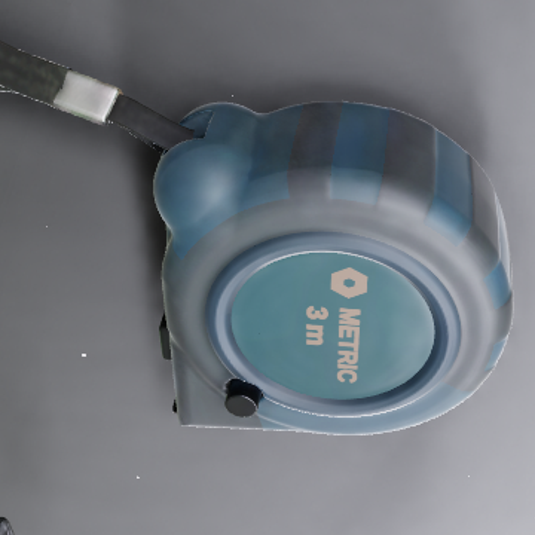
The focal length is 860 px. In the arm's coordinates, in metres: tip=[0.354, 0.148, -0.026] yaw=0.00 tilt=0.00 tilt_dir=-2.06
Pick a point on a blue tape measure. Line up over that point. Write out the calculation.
Blue tape measure: at (311, 286)
Where the gripper would land: (358, 337)
Offset right in the picture: about -0.008 m
Offset up in the picture: about 0.010 m
Picture right, in the arm's axes = (cos(yaw), sin(yaw)) = (cos(0.00), sin(0.00)) = (1.000, 0.000)
Picture up, in the arm's axes = (-sin(yaw), cos(yaw)) = (0.000, 1.000)
Move = offset right * picture right + offset up * picture up = -0.008 * (1.000, 0.000) + 0.010 * (0.000, 1.000) = (-0.008, 0.010) m
Target = tip + move = (0.354, 0.148) + (-0.008, 0.010) = (0.346, 0.158) m
Length of the move = sqrt((-0.008)^2 + 0.010^2) = 0.013 m
Lined up before moving (within 0.02 m)? 0.013 < 0.02, so yes
